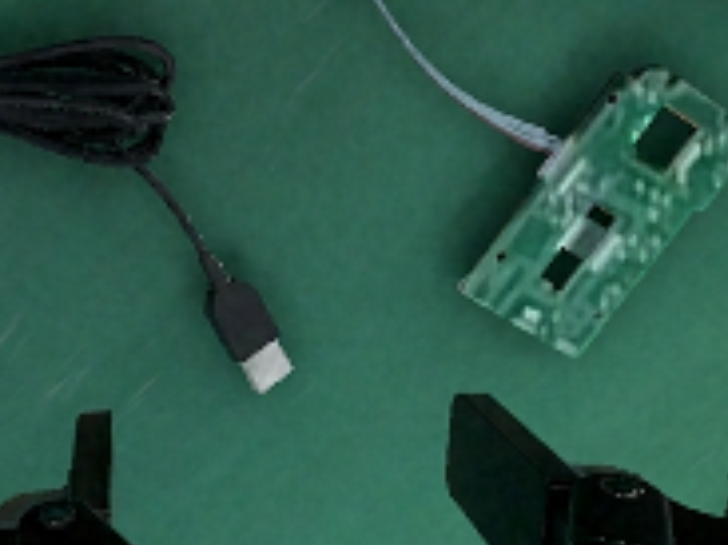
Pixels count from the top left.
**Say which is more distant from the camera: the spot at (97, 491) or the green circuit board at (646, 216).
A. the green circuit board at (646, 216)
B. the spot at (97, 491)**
A.

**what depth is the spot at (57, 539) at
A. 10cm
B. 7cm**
A.

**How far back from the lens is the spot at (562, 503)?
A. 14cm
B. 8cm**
A.

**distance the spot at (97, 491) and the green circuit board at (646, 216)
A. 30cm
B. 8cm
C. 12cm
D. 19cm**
D.

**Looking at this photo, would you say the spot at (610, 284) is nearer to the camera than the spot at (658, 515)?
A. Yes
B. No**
B.

